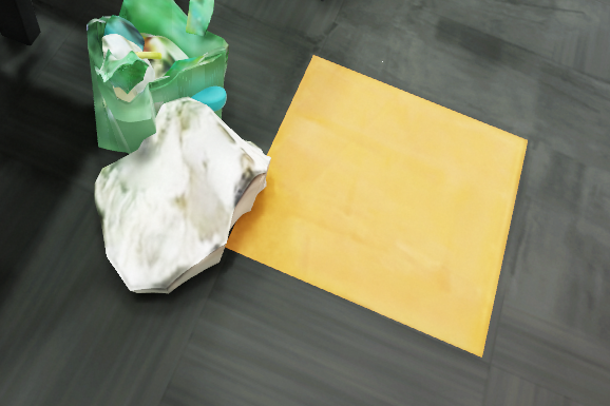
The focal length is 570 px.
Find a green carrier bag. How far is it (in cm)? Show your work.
Location: (188, 56)
Edges: (91, 78), (229, 49)
Size in the image = √((229 − 91)² + (78 − 49)²) = 141 px
Actual size ≈ 29.2 cm
Depth = focal length × actual size / size in the image = 570 × 29.2 / 141 = 118.0 cm
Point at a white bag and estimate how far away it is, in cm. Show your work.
Location: (148, 226)
Edges: (114, 265), (236, 135)
Size in the image = √((236 − 114)² + (265 − 135)²) = 178 px
Actual size ≈ 36.5 cm
Depth = focal length × actual size / size in the image = 570 × 36.5 / 178 = 116.9 cm
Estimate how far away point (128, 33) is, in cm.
118.1
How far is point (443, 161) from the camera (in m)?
1.431
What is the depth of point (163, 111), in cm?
117.5
